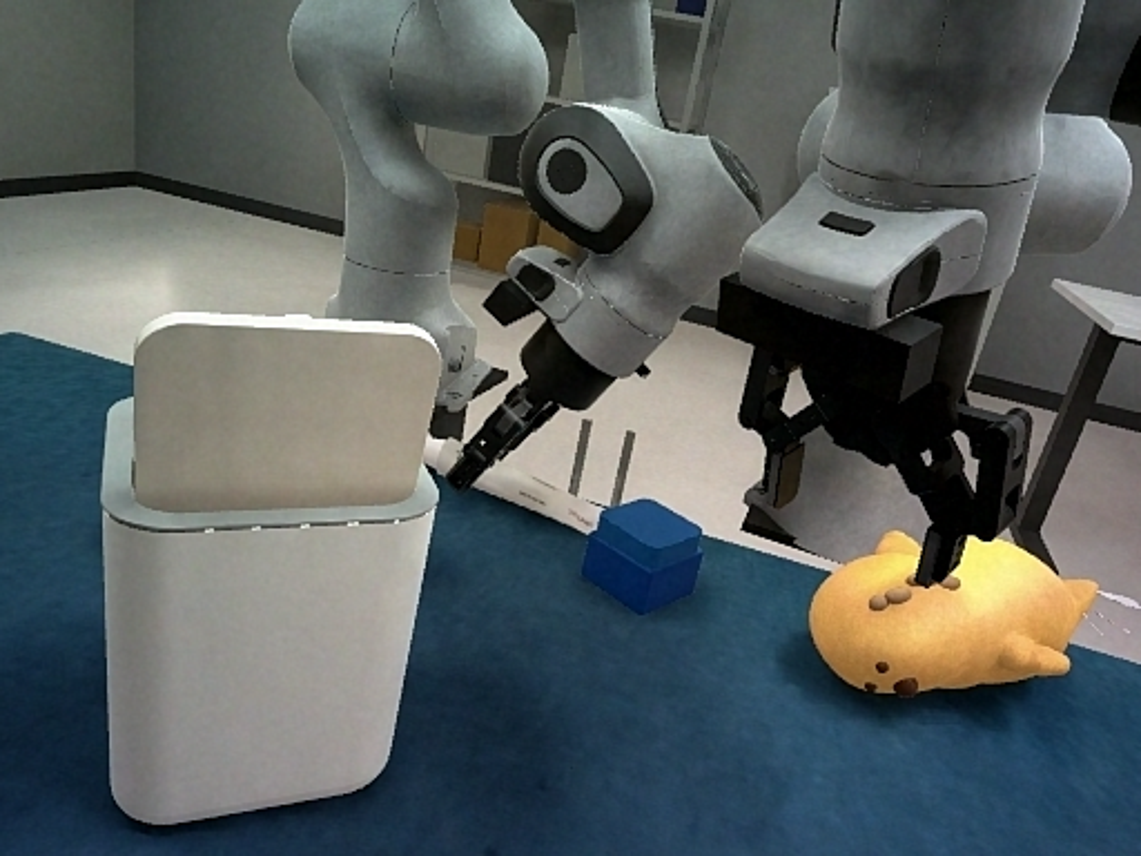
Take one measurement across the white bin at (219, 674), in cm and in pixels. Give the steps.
Real span ≈ 12.9 cm
Edges: (104, 567), (423, 572)
Span in the image = sqrt((423 - 104)^2 + (572 - 567)^2) = 319 px
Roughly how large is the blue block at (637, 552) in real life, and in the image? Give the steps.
Real span ≈ 8.9 cm
Edges: (597, 529), (695, 585)
Span in the image = sqrt((695 - 597)^2 + (585 - 529)^2) = 113 px
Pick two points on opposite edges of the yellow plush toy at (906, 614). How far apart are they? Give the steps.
Real span ≈ 17.9 cm
Edges: (811, 606), (1073, 628)
Span in the image = sqrt((1073 - 811)^2 + (628 - 606)^2) = 263 px
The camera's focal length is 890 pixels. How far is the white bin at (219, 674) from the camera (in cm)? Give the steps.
Depth = focal length * real span / span in the image = 890 * 12.9 / 319 = 36.0 cm
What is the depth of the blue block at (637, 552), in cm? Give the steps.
Depth = focal length * real span / span in the image = 890 * 8.9 / 113 = 70.1 cm
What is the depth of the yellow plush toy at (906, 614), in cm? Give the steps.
Depth = focal length * real span / span in the image = 890 * 17.9 / 263 = 60.6 cm
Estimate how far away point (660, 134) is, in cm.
64.1
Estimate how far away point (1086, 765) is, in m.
0.580
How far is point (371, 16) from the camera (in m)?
0.808
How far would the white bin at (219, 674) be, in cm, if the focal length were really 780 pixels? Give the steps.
Depth = focal length * real span / span in the image = 780 * 12.9 / 319 = 31.5 cm
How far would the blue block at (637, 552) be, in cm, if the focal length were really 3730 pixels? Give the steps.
Depth = focal length * real span / span in the image = 3730 * 8.9 / 113 = 293.8 cm
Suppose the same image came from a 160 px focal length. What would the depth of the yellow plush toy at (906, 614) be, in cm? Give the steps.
Depth = focal length * real span / span in the image = 160 * 17.9 / 263 = 10.9 cm
